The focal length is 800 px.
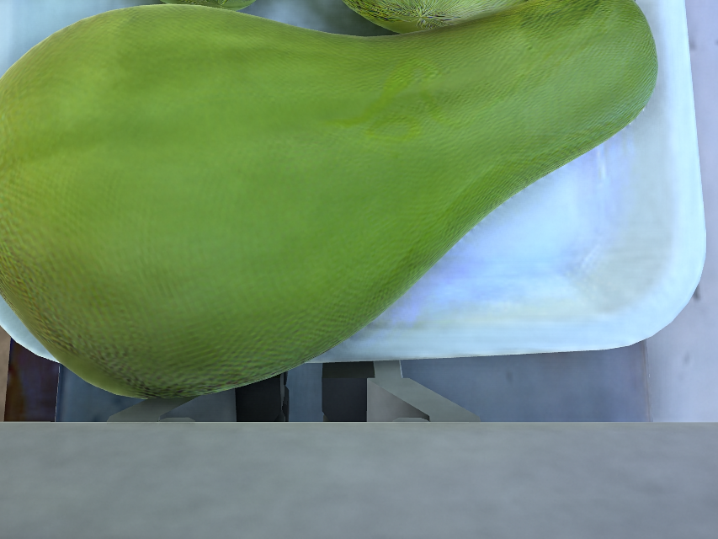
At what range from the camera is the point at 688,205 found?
0.507 ft

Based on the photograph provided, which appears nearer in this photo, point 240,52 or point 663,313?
point 240,52

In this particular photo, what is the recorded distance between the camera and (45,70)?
0.12 meters

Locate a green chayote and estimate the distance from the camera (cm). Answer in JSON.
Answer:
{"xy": [171, 141], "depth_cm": 11.5}

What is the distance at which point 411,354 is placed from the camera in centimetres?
14.8

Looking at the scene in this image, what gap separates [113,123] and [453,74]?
54 millimetres

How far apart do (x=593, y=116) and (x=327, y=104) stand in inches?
1.77

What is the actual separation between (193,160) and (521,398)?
4.10 inches

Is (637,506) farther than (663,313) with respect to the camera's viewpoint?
No

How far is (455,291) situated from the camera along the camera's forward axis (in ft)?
0.52

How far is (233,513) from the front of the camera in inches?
3.50

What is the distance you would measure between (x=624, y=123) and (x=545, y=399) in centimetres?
7.2

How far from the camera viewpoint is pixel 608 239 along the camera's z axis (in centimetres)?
16.4

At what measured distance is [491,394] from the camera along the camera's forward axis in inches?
7.32

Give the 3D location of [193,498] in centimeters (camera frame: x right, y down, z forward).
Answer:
(-1.9, 2.6, 9.1)

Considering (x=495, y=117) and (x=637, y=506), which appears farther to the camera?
(x=495, y=117)

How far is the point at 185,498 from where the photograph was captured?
9.1 centimetres

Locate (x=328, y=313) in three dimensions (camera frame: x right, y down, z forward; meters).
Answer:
(-0.005, 0.007, 0.126)
